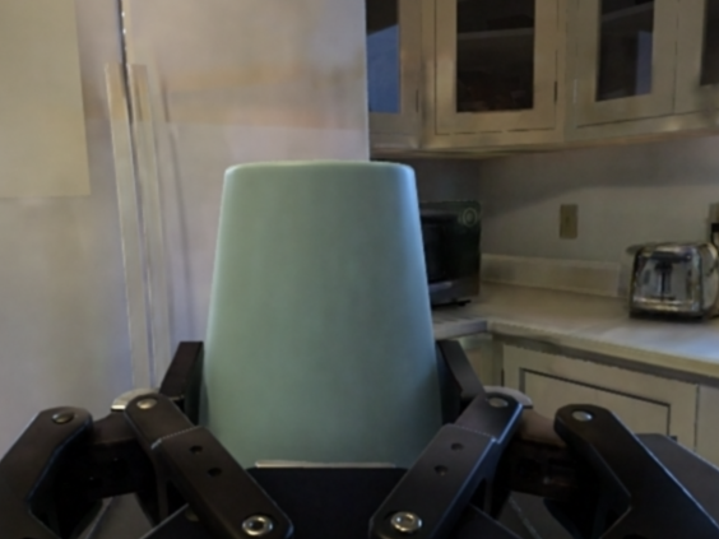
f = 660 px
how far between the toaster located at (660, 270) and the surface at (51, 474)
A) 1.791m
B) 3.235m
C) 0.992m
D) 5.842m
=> A
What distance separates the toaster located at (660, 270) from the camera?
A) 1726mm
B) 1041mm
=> A
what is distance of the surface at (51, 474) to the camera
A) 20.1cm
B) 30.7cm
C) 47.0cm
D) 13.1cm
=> D
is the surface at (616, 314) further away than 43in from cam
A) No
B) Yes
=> B
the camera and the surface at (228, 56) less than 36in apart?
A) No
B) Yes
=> A
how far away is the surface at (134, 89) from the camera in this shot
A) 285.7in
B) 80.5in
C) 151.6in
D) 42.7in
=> D
